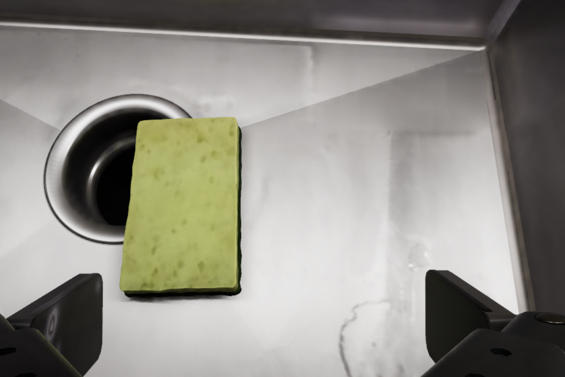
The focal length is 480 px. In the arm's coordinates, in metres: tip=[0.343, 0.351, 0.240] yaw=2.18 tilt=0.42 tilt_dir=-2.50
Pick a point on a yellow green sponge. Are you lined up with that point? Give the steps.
Yellow green sponge: pixel (204, 198)
Spot straight below the gripper: (273, 333)
Error right in the image ~ -0.044 m
Error up in the image ~ 0.079 m
Image right, in the arm's axes = (cos(yaw), sin(yaw)) = (cos(2.18), sin(2.18)) = (-0.572, 0.820)
Image up, in the arm's axes = (-sin(yaw), cos(yaw)) = (-0.820, -0.572)
Move = error right * image right + error up * image up = -0.044 * (-0.572, 0.820) + 0.079 * (-0.820, -0.572) = (-0.040, -0.081) m
Target = tip + move = (0.343, 0.351) + (-0.040, -0.081) = (0.303, 0.270) m
Length of the move = sqrt((-0.040)**2 + (-0.081)**2) = 0.090 m
Lined up (within 0.02 m)? 0.090 >= 0.02, so no
